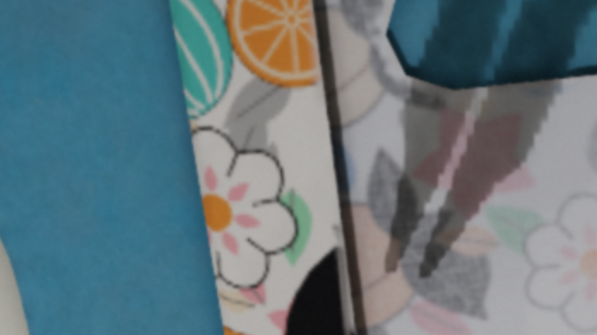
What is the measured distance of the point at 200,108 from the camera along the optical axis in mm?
241

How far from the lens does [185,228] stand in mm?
260

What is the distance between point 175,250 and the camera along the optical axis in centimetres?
26.2

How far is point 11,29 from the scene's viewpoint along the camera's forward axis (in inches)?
9.92

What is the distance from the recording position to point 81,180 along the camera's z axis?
0.856 feet

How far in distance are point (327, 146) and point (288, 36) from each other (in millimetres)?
38

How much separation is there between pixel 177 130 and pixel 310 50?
0.06 metres

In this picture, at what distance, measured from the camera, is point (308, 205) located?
24.2 cm

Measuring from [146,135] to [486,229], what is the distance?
125mm

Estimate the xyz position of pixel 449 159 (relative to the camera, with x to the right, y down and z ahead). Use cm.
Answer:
(5.1, -0.3, 23.8)

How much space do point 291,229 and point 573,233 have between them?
97 mm

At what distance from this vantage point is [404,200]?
243 mm

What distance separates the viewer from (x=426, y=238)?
246mm

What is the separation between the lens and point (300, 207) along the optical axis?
0.796ft

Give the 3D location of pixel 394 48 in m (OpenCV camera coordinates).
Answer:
(0.032, -0.039, 0.234)

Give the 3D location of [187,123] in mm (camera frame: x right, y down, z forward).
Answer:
(-39, -15, 250)

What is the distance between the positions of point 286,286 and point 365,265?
2.9cm

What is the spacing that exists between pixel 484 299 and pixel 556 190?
0.152 feet
